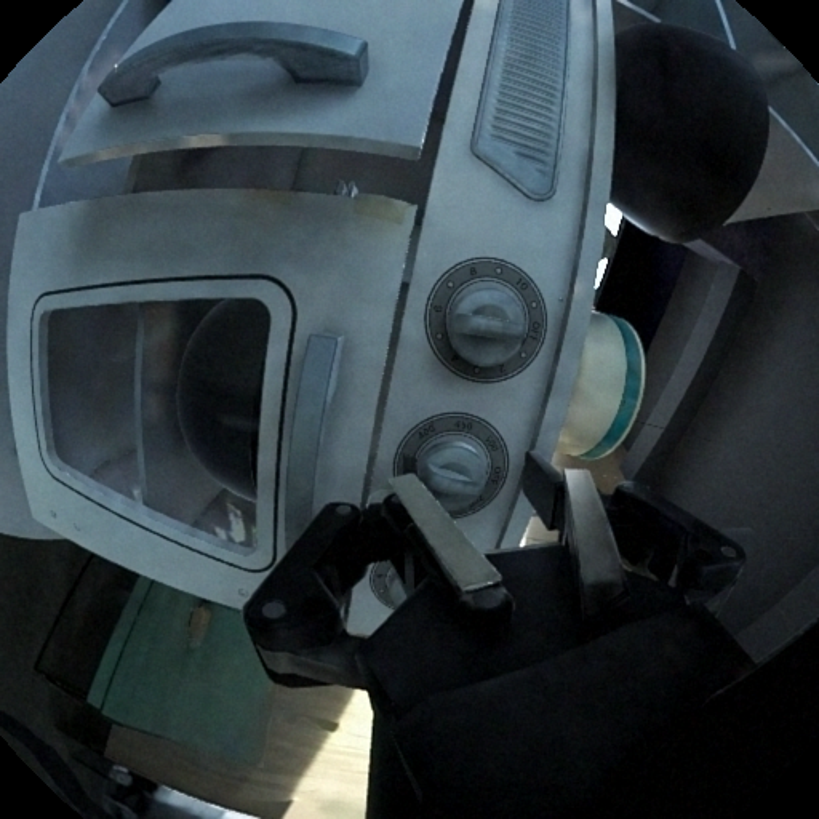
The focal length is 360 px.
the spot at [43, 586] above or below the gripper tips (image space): Below.
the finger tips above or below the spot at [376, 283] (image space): Below.
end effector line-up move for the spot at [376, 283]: 1.7 in to the left / 3.4 in up.
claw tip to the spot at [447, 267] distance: 3.7 in.
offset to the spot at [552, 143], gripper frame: 1.7 in to the right / 6.5 in up / 0.4 in forward.
